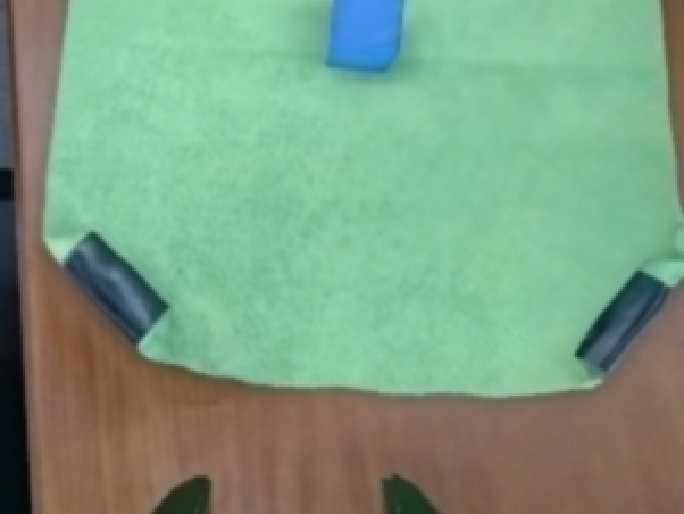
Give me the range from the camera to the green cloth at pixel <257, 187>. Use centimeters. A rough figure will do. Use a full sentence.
From where the picture was taken, the green cloth at pixel <257, 187> is about 19 cm away.
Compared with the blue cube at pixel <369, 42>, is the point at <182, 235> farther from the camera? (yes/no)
yes
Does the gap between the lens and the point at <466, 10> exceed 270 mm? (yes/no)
no
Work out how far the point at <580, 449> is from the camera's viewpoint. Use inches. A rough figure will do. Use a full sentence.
The distance between the lens and the point at <580, 449> is 9 in.
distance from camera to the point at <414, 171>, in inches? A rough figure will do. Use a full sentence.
Along the camera's viewing axis, the point at <414, 171> is 8 in out.
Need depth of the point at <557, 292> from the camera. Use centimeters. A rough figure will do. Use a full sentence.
The z-distance from the camera to the point at <557, 292> is 21 cm.
